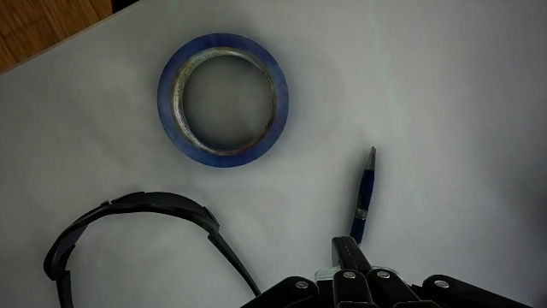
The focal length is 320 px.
the blue pen at (366, 185) distance from the blue tape roll at (167, 109) (mm) ... 163
the black sunglasses at (153, 200) distance from point (26, 275) (mm) ... 151
point (447, 205) distance from point (422, 224) (mm) ... 26
point (138, 78) distance from point (183, 60) (mm) ... 51
point (538, 241) distance from point (88, 9) (mm) ... 1093
camera range to point (138, 78) (mm) ... 250
measured depth of point (26, 275) (mm) ... 276
